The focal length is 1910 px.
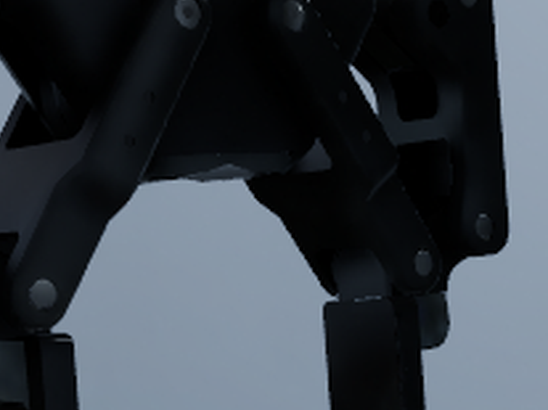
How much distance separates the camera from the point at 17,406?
0.33 metres

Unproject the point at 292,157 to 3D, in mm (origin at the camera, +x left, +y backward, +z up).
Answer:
(-4, -363, 9)

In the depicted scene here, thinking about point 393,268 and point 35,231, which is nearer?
point 35,231

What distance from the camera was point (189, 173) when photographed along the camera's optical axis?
0.35 metres

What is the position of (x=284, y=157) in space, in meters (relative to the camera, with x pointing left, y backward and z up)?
(-0.002, -0.361, 0.009)

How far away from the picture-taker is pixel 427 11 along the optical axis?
38.3cm

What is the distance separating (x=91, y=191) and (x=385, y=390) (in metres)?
0.08

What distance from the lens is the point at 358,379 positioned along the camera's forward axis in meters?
0.38

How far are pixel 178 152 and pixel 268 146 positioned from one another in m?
0.02

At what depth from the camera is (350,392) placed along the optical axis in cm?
38.6

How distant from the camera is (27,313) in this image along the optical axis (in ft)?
1.05

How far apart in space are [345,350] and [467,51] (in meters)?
0.07

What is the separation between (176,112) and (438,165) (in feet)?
0.26

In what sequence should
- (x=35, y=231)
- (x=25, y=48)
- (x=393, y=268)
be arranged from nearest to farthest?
(x=35, y=231) → (x=25, y=48) → (x=393, y=268)

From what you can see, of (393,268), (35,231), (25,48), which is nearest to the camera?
(35,231)

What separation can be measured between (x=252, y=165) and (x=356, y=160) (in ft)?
0.07

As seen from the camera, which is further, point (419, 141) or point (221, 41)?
point (419, 141)

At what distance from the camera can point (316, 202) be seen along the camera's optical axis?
377 mm

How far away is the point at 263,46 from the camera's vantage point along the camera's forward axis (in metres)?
0.36

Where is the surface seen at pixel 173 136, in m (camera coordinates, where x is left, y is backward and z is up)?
(0.018, -0.344, 0.012)

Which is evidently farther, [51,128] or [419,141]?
[419,141]

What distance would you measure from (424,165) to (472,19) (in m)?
0.04

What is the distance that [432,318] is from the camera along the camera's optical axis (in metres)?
0.39
